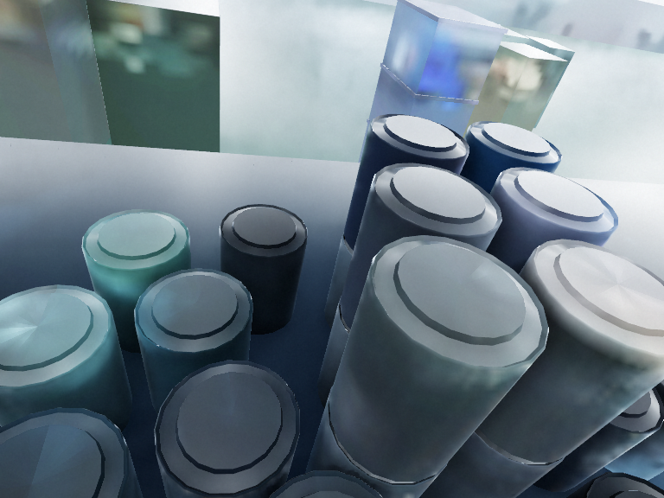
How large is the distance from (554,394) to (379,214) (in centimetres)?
9.7

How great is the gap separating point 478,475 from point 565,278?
0.113 m

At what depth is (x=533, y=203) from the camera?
192 millimetres

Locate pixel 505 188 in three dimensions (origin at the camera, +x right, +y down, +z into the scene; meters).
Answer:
(0.089, -0.031, 0.203)

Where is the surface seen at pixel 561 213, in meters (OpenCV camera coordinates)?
(0.108, -0.016, 0.187)

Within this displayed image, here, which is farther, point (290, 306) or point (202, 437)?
point (290, 306)

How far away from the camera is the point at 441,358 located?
0.364ft

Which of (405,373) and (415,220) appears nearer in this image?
(405,373)

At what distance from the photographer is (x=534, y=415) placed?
0.160 m

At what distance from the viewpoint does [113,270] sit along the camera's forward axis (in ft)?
0.739

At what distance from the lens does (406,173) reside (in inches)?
7.40

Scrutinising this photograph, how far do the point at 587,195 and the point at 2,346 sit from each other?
28.7cm

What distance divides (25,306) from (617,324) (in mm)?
251

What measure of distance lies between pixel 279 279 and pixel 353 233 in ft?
0.195

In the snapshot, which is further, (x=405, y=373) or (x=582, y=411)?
(x=582, y=411)

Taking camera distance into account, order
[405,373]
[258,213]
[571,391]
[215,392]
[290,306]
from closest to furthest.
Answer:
[405,373] → [571,391] → [215,392] → [258,213] → [290,306]

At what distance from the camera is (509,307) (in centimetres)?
12.8

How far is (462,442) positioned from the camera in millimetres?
146

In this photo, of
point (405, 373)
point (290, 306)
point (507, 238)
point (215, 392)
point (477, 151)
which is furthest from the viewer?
point (290, 306)

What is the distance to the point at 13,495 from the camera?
13.6cm

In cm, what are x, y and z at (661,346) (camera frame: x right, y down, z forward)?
(10.9, 3.2, 13.1)

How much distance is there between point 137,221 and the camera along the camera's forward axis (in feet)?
0.836
